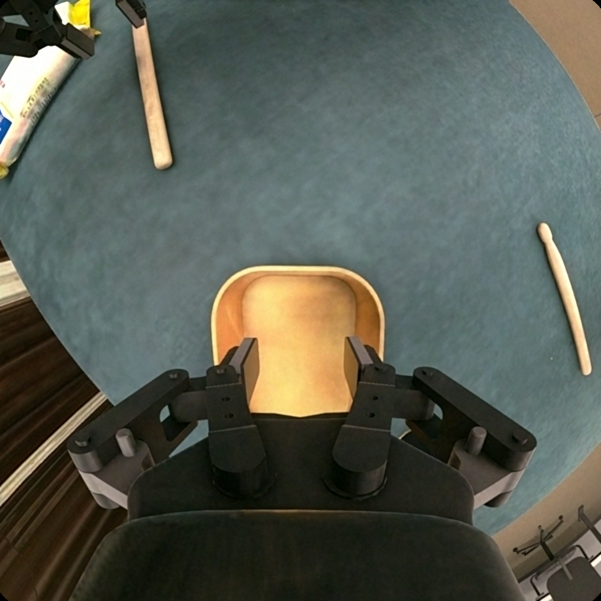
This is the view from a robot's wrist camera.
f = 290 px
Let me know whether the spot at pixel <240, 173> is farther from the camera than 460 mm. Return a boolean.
False

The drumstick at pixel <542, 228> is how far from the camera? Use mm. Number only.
210

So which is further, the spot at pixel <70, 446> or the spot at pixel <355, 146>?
spot at pixel <355, 146>

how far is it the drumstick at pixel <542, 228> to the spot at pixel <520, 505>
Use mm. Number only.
492

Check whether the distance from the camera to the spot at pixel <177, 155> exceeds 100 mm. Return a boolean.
True

